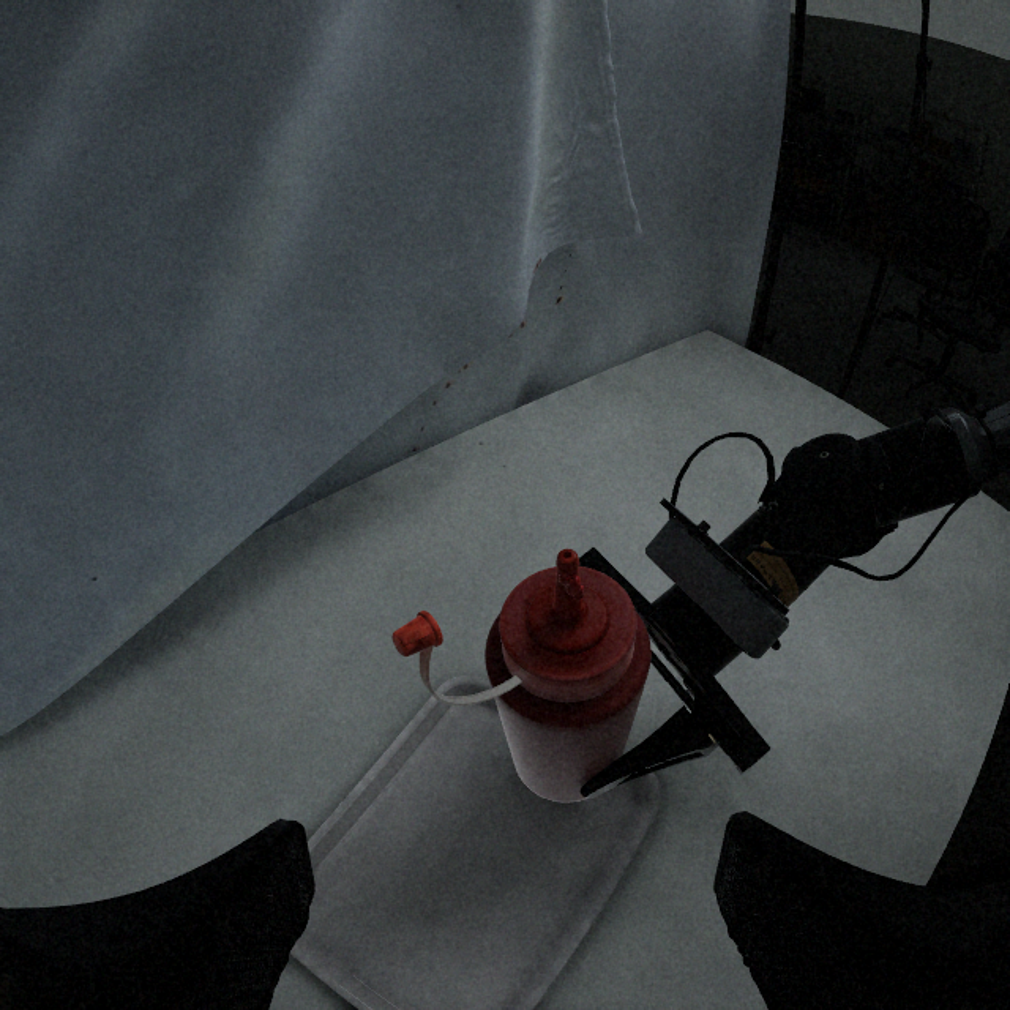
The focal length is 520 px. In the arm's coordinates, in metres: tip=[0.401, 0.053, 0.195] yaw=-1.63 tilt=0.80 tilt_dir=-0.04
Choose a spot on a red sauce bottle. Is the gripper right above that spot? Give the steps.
Red sauce bottle: at (575, 756)
Spot straight below the gripper: (517, 908)
Error right in the picture ≈ 0.027 m
Error up in the picture ≈ 0.064 m
Picture right, in the arm's axes = (cos(yaw), sin(yaw)) = (cos(-1.63), sin(-1.63)) = (-0.059, -0.998)
Picture up, in the arm's axes = (-sin(yaw), cos(yaw)) = (0.998, -0.059)
Move = error right × picture right + error up × picture up = 0.027 × (-0.059, -0.998) + 0.064 × (0.998, -0.059) = (0.062, -0.031) m
Goal = tip + move = (0.401, 0.053) + (0.062, -0.031) = (0.463, 0.022) m
Length of the move = √(0.062² + (-0.031)²) = 0.069 m
Lined up (within 0.02 m)? 0.069 ≥ 0.02, so no
